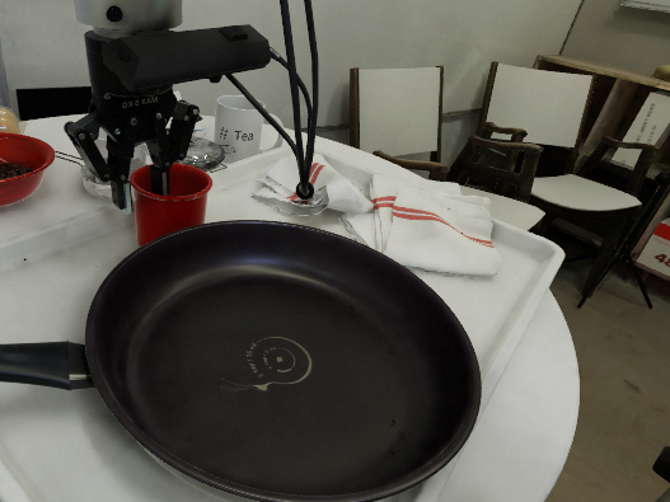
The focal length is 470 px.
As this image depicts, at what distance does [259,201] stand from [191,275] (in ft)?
0.72

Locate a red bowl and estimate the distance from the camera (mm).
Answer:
[23, 154], 589 mm

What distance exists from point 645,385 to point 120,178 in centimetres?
186.0

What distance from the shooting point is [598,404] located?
162.8 centimetres

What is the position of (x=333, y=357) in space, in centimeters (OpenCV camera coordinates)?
(-0.9, 9.6, 43.7)

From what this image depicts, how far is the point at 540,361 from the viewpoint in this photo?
1.704ft

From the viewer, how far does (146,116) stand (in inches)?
16.51

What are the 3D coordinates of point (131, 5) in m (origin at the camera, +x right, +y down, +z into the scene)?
(-0.159, -0.188, 0.334)

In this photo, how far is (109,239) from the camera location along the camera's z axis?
51.4 centimetres

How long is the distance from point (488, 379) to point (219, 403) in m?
0.23

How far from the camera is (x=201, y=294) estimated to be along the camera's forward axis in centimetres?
46.4

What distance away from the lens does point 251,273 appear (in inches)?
20.07

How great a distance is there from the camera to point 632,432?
1.56 m

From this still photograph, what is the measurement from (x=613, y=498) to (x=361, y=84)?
1.31 m

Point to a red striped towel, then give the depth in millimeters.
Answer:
[437,239], 631 millimeters

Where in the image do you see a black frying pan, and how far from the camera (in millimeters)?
[272,332], 444 millimeters

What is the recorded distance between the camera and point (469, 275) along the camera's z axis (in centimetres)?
61.0
